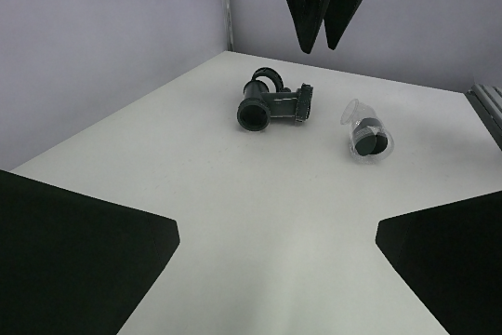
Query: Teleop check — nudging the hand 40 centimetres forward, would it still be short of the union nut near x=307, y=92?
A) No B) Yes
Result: A
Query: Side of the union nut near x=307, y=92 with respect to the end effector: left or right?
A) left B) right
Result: B
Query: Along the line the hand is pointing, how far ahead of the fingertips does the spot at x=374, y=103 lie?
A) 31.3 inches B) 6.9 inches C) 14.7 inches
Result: C
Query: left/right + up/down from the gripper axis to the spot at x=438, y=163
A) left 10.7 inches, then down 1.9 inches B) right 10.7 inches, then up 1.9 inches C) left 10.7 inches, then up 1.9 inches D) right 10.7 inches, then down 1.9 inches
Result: D
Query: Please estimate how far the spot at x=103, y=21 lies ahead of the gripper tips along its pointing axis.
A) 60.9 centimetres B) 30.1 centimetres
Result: B
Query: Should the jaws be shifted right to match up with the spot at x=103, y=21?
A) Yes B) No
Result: B
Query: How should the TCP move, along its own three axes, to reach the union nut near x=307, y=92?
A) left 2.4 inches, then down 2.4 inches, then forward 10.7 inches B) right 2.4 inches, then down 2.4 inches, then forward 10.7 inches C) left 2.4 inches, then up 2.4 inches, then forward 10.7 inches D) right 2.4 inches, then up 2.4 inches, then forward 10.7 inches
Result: D
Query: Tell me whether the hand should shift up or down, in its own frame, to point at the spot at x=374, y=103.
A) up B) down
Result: A
